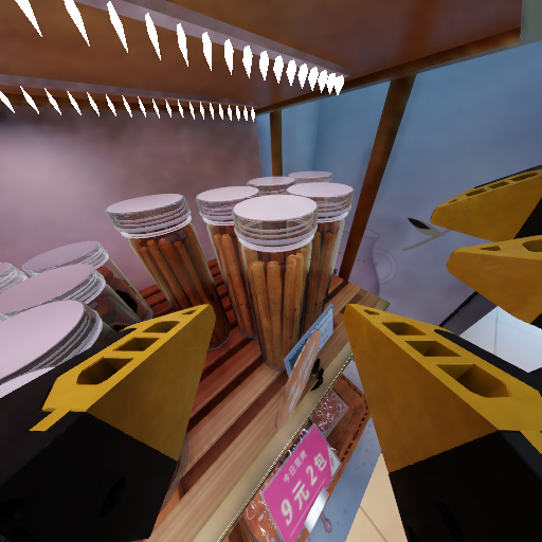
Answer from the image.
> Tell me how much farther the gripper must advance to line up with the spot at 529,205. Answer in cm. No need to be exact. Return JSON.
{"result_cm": 7}
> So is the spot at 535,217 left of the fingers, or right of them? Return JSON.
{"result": "right"}
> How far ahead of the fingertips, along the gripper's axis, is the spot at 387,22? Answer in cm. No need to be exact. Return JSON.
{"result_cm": 12}
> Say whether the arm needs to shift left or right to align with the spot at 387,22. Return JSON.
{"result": "right"}
